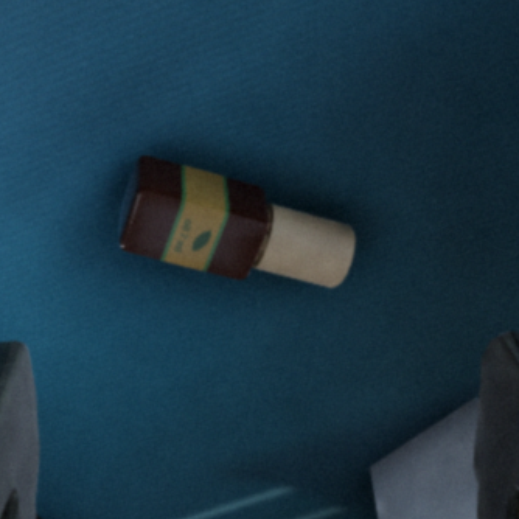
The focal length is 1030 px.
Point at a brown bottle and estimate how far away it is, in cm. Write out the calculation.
Location: (173, 222)
Edge pixels: (122, 199), (264, 238)
Size in pixels = sqrt((264 - 122)^2 + (238 - 199)^2) = 147 px
Actual size ≈ 3.7 cm
Depth = focal length * actual size / size in pixels = 1030 * 3.7 / 147 = 25.9 cm
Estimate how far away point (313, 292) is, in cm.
28.7
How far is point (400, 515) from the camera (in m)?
0.308
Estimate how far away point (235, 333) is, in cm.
29.6
